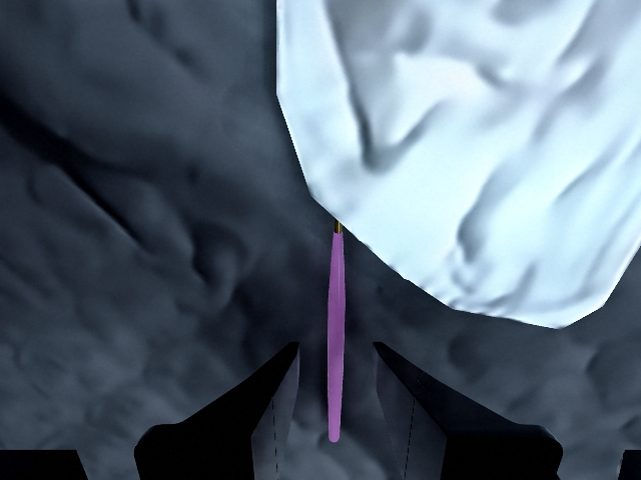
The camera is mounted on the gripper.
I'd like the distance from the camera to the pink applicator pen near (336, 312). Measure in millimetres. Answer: Somewhere near 154 mm.
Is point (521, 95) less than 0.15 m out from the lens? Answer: Yes
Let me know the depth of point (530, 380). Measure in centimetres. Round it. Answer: 18 cm.
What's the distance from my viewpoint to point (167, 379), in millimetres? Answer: The depth is 184 mm.
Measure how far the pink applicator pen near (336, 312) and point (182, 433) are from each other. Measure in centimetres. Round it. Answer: ~8 cm
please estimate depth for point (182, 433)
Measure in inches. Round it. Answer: 3 in or so.
